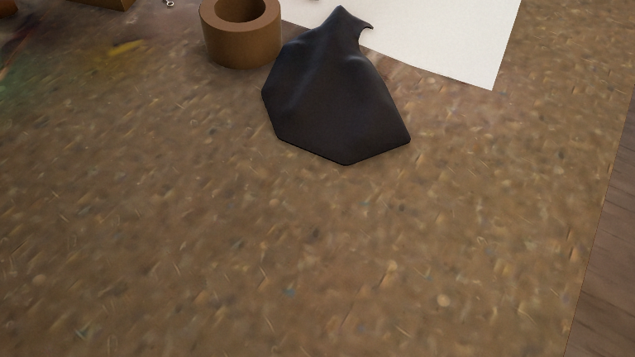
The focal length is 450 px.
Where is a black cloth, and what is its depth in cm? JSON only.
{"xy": [345, 116], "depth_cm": 44.1}
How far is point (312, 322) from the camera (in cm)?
32.6
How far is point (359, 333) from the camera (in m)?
0.322
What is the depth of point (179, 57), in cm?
49.8
